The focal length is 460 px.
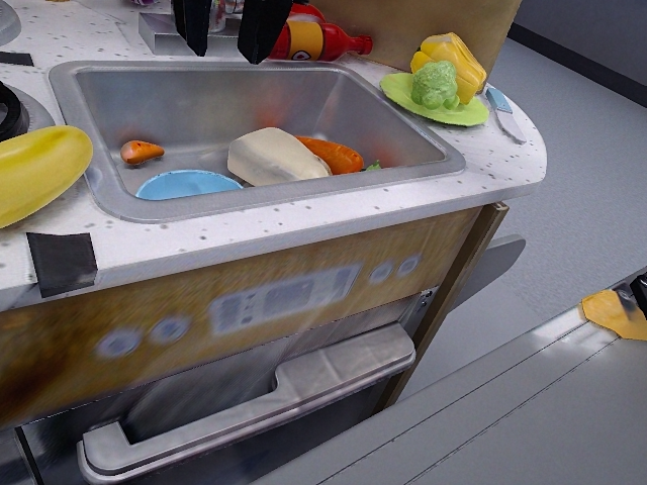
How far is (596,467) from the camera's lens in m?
0.135

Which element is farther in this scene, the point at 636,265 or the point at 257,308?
the point at 636,265

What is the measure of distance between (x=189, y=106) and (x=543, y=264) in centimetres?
113.7

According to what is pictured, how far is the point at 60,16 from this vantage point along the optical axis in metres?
0.393

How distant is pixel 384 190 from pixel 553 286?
1.062 metres

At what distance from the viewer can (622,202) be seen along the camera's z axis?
5.434 feet

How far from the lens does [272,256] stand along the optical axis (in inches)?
10.06

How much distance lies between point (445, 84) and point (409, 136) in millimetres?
49

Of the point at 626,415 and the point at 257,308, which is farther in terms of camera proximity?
the point at 257,308

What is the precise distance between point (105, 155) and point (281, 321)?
0.145m

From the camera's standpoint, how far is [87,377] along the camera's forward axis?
24.2 cm

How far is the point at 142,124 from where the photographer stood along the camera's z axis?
14.45 inches

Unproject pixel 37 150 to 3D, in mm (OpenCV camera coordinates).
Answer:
(-120, -39, 195)

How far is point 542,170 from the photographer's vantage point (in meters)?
0.368

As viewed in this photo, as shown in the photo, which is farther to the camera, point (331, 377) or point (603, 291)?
point (331, 377)

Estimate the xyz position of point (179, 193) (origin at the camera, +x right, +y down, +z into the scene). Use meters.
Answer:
(-0.104, -0.036, 0.335)

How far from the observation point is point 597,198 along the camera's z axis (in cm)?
163.8
